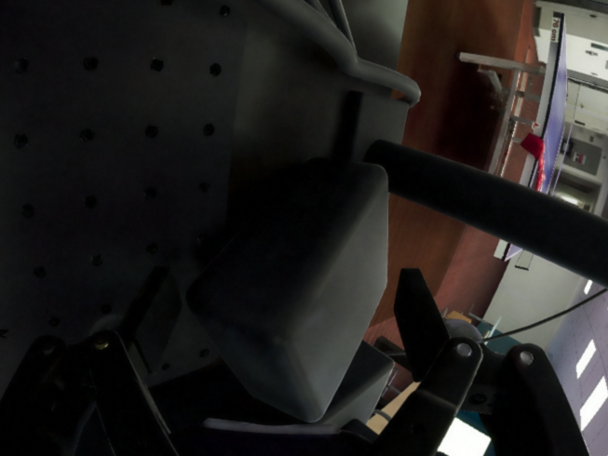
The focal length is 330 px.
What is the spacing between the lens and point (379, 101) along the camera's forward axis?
19.6cm

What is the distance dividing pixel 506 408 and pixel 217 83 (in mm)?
155

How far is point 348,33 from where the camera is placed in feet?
0.49

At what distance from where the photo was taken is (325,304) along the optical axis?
12.5cm

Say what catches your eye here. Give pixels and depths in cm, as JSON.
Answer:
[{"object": "rounded rectangular box", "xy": [316, 265], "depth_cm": 12.1}]

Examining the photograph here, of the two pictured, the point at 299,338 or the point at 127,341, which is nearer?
the point at 127,341

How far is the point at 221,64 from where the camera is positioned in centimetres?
12.0

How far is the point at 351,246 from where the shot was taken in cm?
13.8

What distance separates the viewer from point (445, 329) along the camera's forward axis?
8.8 cm

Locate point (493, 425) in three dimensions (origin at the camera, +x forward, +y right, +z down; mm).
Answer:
(74, 56, 59)

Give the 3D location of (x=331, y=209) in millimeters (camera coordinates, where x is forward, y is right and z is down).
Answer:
(144, 12, -8)

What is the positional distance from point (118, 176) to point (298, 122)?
0.10 meters

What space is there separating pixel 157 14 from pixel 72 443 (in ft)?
0.48

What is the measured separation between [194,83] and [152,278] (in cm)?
7.6

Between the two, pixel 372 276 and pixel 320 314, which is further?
pixel 372 276

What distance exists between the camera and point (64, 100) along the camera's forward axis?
0.280 ft

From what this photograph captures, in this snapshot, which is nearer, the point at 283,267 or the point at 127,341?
the point at 127,341

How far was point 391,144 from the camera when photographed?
0.20m
